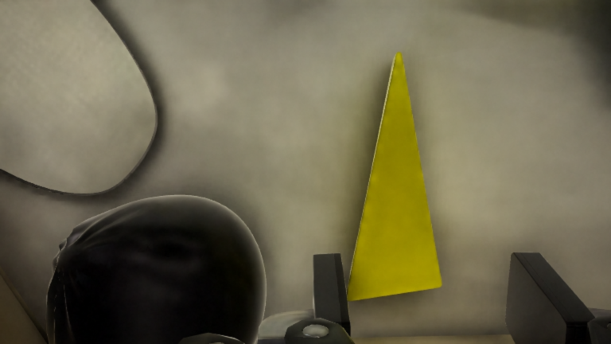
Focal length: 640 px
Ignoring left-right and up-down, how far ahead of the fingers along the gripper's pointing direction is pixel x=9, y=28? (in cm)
4.1 centimeters
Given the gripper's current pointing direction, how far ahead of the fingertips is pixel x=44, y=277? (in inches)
1.2 inches
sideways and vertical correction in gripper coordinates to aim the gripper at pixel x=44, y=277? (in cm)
left 11.2 centimeters / down 1.3 centimeters
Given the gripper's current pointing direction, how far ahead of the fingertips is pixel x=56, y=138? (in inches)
1.2 inches
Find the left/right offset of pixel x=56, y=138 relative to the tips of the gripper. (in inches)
left 4.1 inches
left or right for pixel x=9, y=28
left
